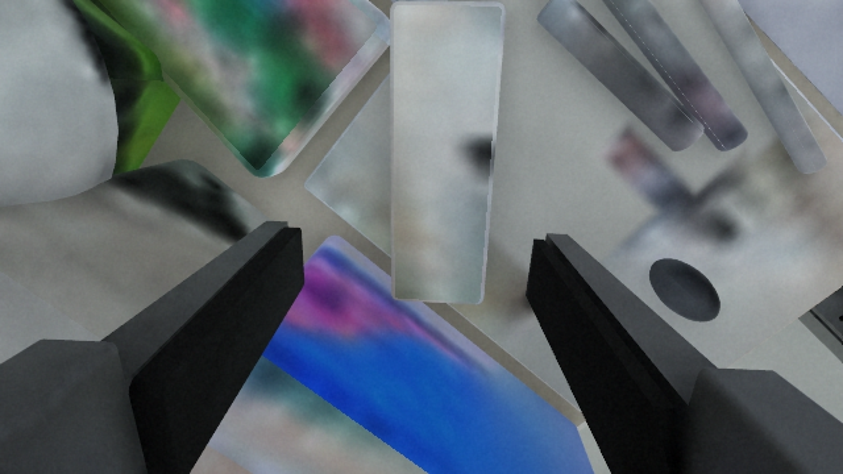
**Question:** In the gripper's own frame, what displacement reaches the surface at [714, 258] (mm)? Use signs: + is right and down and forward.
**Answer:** (116, 32, 77)

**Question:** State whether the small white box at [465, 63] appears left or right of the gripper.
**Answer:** right

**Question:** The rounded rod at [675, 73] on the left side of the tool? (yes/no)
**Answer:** No.

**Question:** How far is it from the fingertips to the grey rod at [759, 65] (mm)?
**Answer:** 136

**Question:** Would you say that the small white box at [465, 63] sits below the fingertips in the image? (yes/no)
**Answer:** No.

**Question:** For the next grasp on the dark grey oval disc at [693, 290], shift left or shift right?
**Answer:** right

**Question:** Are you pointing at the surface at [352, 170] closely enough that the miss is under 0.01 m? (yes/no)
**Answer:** No.

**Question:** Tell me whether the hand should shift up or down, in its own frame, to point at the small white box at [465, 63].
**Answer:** up

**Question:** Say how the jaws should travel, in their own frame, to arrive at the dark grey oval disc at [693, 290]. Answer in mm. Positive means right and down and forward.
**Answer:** (101, 38, 63)

